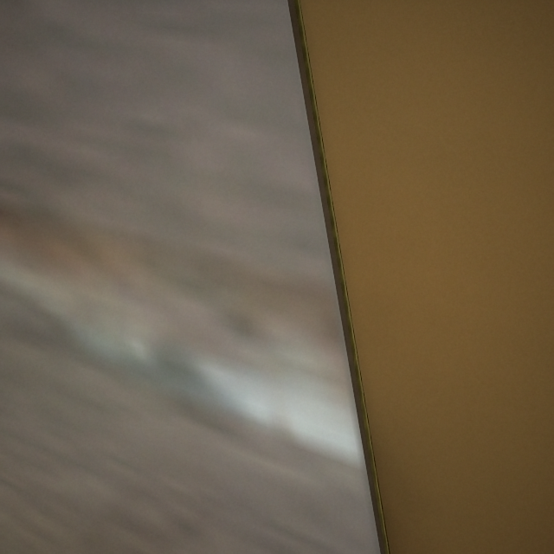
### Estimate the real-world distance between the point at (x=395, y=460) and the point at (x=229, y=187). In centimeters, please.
22.6 cm

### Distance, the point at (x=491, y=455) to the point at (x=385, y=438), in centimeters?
8.9 cm

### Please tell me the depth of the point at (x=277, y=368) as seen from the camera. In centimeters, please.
90.0 cm

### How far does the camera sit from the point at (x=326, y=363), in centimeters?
86.1 cm

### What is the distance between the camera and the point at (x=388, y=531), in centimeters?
92.3 cm

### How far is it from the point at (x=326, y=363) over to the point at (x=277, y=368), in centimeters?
5.2 cm

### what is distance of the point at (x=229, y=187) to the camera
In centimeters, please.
83.7 cm

